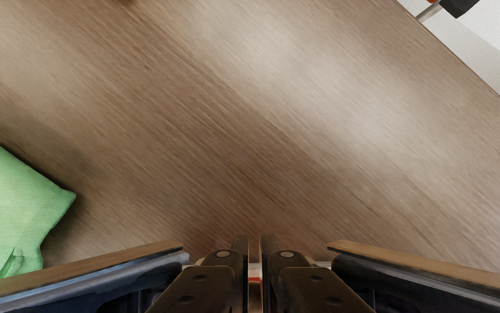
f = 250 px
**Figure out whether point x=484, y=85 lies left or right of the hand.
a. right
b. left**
a

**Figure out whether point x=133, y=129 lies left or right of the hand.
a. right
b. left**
b

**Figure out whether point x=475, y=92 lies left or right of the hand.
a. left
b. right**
b

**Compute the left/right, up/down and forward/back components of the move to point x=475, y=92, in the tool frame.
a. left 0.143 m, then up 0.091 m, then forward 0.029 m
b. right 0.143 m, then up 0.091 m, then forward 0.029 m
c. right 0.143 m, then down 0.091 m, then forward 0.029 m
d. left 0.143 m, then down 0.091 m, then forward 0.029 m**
b

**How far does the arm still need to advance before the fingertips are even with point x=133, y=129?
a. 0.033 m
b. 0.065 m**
a

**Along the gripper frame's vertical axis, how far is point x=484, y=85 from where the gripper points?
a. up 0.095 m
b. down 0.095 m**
a

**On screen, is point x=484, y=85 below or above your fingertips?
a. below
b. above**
b

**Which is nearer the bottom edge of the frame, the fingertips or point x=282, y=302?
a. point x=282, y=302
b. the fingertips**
a

